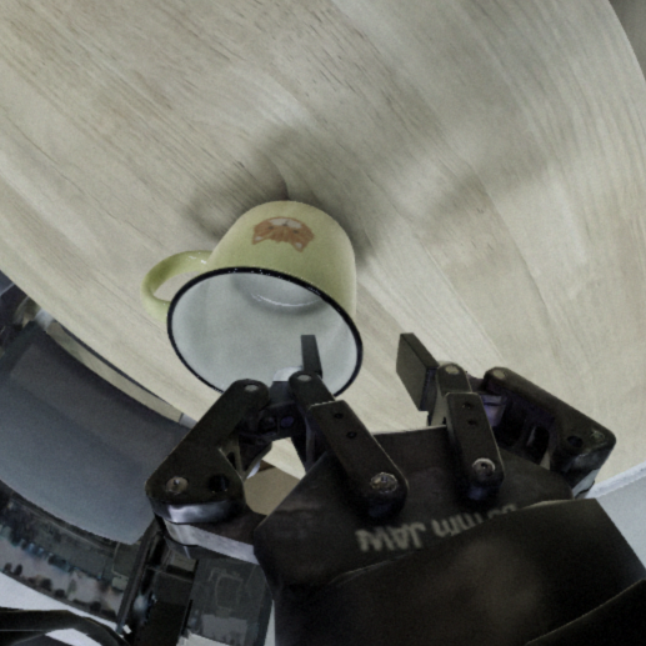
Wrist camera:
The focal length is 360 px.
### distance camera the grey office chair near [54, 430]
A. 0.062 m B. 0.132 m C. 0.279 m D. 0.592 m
D

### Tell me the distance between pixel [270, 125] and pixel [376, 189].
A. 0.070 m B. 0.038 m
A

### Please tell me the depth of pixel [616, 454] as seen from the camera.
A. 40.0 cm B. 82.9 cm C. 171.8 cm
A

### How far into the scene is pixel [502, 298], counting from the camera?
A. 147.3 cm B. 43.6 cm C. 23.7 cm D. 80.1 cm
C

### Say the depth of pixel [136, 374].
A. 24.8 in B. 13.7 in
B

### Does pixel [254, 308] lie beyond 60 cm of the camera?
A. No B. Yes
A

